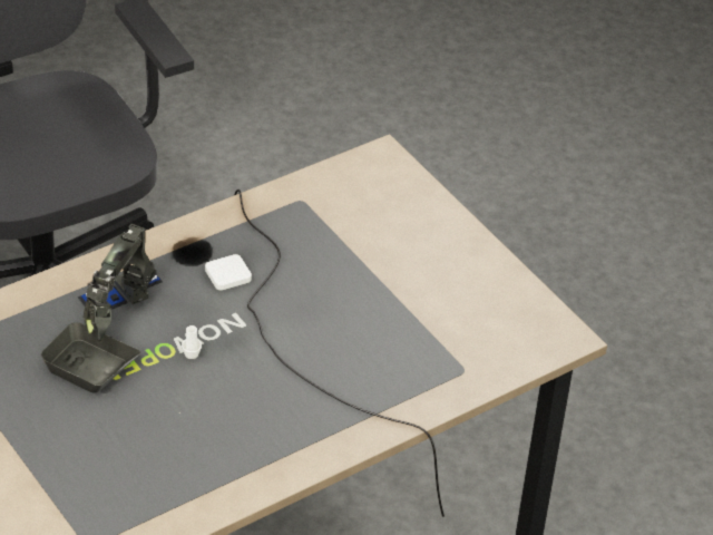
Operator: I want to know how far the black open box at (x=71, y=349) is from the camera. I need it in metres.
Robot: roughly 3.98 m
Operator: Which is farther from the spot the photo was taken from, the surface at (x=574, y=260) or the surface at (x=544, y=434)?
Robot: the surface at (x=574, y=260)
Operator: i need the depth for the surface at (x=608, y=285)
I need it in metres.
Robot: roughly 5.29 m
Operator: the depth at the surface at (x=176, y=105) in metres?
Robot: roughly 5.70 m
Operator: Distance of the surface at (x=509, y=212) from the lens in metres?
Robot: roughly 5.46 m
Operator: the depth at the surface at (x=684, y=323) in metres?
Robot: roughly 5.20 m
